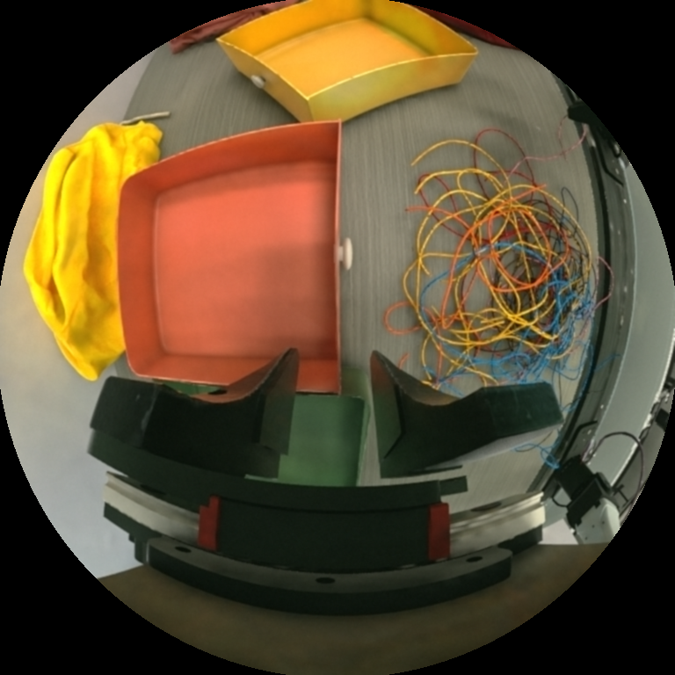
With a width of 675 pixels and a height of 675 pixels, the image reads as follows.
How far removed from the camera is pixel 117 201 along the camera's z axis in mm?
140

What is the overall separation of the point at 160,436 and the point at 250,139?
0.18 meters

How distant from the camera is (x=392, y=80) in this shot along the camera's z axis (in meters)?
0.11

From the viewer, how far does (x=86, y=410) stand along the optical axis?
7.47 inches

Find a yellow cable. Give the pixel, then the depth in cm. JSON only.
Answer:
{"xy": [460, 314], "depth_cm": 19.5}

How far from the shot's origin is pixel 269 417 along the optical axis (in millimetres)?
84

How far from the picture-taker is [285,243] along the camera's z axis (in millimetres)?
190

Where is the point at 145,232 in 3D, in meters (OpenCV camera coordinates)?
(-0.194, -0.106, 0.165)

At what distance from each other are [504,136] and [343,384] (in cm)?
31.4

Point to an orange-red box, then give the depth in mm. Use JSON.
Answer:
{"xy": [257, 269], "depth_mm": 195}

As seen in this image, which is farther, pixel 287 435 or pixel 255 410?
pixel 287 435

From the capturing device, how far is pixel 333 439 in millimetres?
243

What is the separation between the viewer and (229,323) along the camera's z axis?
208mm

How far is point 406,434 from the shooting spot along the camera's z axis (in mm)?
73

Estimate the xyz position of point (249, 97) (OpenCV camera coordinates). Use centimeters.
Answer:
(-9.9, -26.8, 15.1)

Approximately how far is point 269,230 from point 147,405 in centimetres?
19.2

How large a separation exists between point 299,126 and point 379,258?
0.13 meters

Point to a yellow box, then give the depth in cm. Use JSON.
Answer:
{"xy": [357, 77], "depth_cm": 9.5}

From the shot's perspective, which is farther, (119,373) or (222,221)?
(119,373)

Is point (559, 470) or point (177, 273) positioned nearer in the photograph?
point (177, 273)
